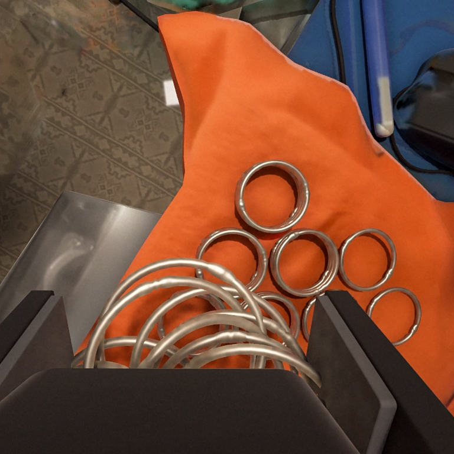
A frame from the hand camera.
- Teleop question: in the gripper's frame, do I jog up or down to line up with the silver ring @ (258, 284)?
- The gripper should go down.
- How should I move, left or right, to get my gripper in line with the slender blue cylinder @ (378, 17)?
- Right for the slender blue cylinder @ (378, 17).
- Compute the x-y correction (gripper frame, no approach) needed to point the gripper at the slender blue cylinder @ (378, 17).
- Go 11.7 centimetres right and 11.4 centimetres up.
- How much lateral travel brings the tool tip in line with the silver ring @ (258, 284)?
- Estimate: 3.3 centimetres right.
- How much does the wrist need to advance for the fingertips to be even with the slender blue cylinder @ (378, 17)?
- Close to 15.6 centimetres.
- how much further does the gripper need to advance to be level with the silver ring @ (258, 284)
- 5.6 centimetres along the approach axis.
